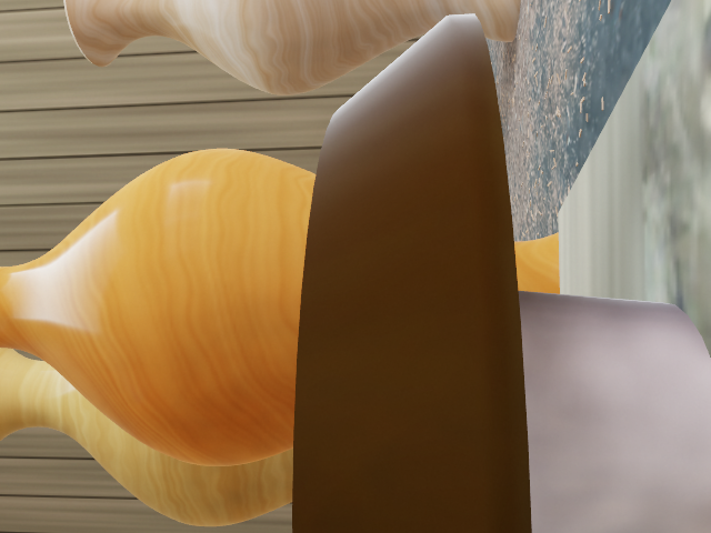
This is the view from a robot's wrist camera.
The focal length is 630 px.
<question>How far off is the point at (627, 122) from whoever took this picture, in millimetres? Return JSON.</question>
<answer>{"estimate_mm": 154}</answer>
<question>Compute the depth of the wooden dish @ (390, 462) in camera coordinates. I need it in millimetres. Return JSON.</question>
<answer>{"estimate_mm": 61}</answer>
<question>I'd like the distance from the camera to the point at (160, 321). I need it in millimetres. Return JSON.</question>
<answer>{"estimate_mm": 602}</answer>
